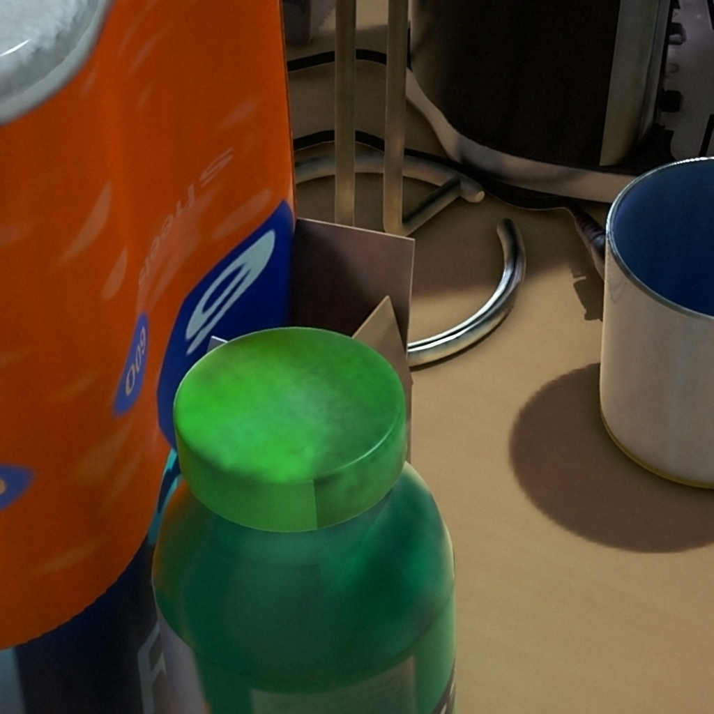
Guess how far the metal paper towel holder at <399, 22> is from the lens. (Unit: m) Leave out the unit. 0.804
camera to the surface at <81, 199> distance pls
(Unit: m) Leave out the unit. 0.519
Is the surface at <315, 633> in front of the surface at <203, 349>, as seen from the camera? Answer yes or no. yes
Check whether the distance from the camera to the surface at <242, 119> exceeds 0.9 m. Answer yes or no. no
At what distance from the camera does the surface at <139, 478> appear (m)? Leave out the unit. 0.602
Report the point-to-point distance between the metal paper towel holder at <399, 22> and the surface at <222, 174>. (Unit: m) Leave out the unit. 0.208
